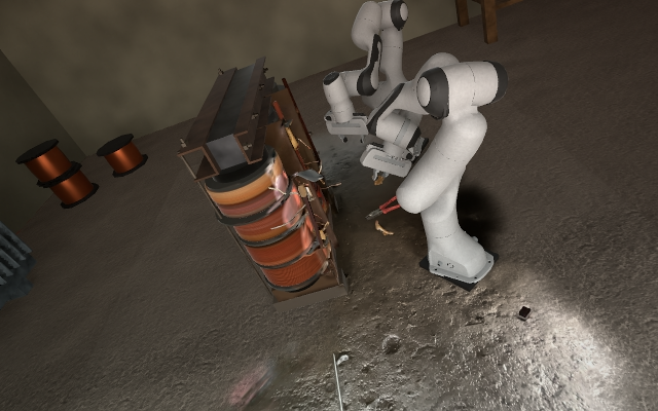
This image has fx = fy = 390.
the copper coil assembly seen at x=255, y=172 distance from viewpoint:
42 inches
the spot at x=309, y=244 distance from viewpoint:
50 inches
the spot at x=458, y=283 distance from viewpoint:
50 inches
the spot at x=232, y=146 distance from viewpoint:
41 inches
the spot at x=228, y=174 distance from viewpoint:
42 inches
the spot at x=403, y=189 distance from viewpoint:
45 inches
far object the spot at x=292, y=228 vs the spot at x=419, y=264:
the spot at x=419, y=264
